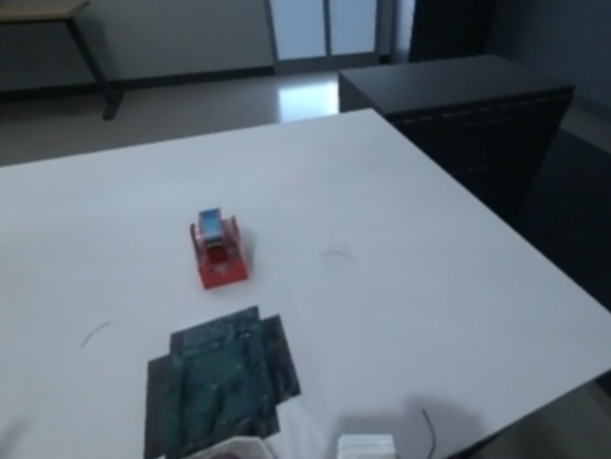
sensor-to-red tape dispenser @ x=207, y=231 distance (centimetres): 43.3
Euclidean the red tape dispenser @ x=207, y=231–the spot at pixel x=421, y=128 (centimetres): 87.1
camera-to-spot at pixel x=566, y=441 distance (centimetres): 79.0
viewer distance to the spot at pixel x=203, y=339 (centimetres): 38.8
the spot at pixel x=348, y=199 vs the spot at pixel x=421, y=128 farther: spot at pixel x=421, y=128
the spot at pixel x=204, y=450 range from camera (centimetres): 29.3
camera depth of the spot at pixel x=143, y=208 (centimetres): 60.4
